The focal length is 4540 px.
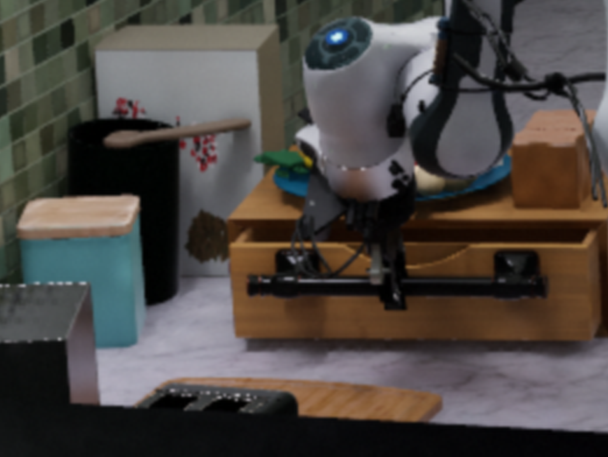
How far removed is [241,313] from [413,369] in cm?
20.6

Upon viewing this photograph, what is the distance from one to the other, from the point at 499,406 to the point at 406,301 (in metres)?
0.23

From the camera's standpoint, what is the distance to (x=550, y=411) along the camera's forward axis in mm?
4477

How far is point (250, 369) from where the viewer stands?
467.3cm

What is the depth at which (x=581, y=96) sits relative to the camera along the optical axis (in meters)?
5.71

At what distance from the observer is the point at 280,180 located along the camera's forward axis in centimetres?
482.6

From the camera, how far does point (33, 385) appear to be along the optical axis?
3906 mm

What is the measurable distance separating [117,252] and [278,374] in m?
0.23

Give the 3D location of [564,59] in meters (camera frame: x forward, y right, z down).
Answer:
(5.906, 0.339, -0.219)

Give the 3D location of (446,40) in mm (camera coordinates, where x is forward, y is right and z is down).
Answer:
(4301, 134, -177)

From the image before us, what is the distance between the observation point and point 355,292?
4.62 meters

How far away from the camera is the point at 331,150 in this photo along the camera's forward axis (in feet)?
14.61

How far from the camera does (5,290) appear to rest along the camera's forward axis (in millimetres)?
4052
